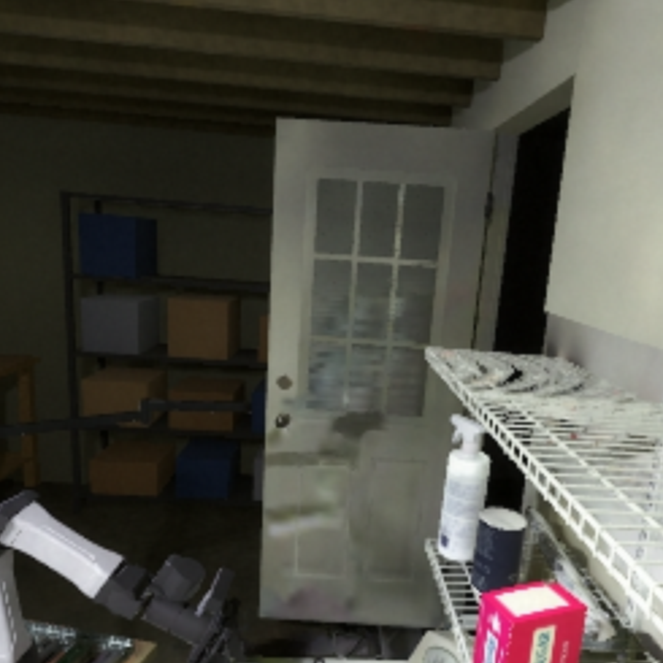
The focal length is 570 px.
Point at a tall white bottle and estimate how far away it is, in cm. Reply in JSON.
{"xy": [458, 507], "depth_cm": 108.4}
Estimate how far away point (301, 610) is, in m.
2.481
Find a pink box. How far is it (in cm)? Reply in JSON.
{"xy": [531, 642], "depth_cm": 71.5}
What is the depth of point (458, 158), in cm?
207.2
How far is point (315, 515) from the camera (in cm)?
238.4
